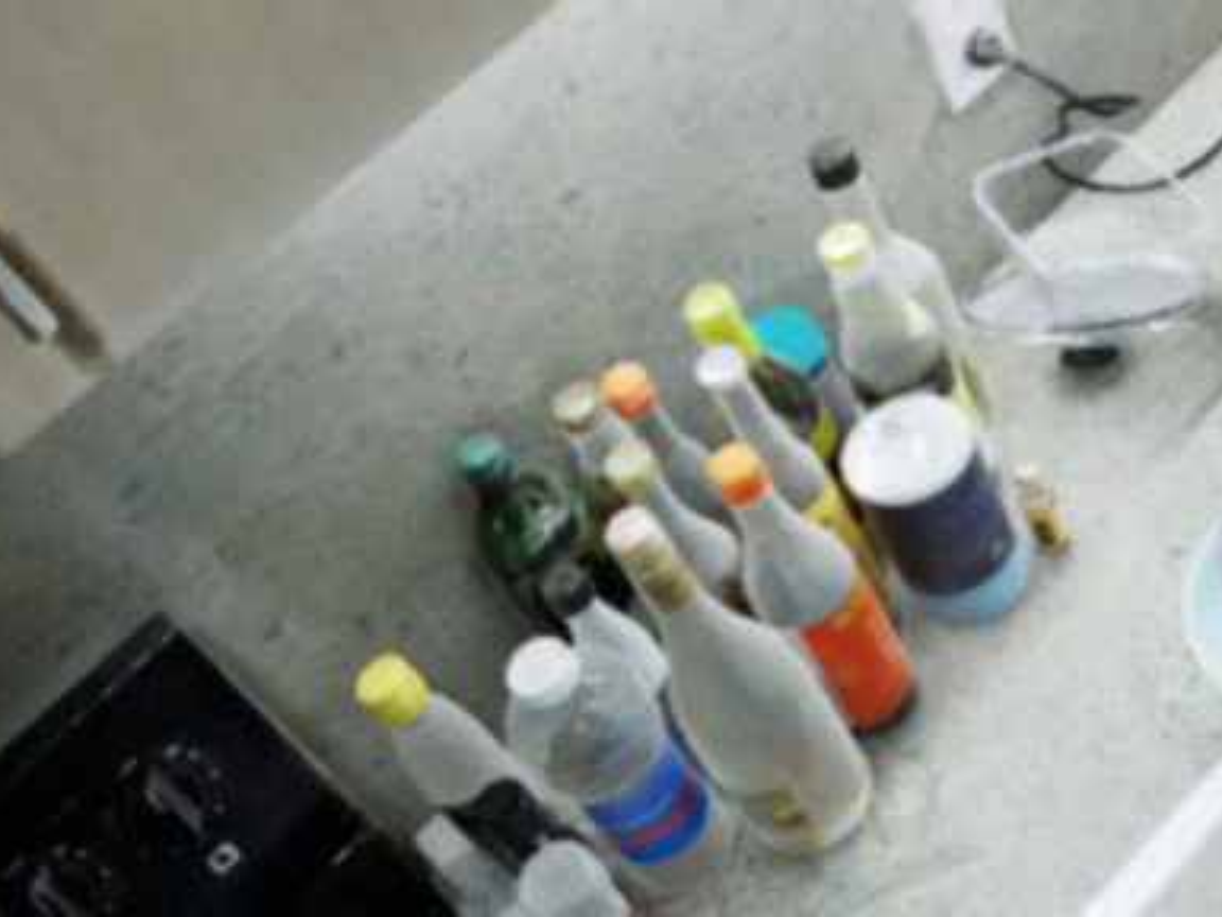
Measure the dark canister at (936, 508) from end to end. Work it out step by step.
True size ~ 16.0 cm
Edge pixels: (884, 405), (991, 617)
Size in the image = sqrt((991 - 884)**2 + (617 - 405)**2) = 237 px
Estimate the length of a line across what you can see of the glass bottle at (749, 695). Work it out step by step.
True size ~ 8.2 cm
Edge pixels: (687, 741), (801, 659)
Size in the image = sqrt((801 - 687)**2 + (741 - 659)**2) = 140 px
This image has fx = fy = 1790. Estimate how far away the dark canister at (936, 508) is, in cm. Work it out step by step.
Depth = focal length * true size / size in the image = 1790 * 16.0 / 237 = 120.8 cm
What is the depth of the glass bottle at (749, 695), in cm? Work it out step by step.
Depth = focal length * true size / size in the image = 1790 * 8.2 / 140 = 104.8 cm
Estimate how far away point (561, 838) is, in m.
1.065
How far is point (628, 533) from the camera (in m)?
0.954
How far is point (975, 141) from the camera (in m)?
1.334
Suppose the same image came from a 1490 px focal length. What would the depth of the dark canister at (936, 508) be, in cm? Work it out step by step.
Depth = focal length * true size / size in the image = 1490 * 16.0 / 237 = 100.6 cm
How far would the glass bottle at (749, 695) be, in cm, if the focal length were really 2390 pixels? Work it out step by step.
Depth = focal length * true size / size in the image = 2390 * 8.2 / 140 = 140.0 cm
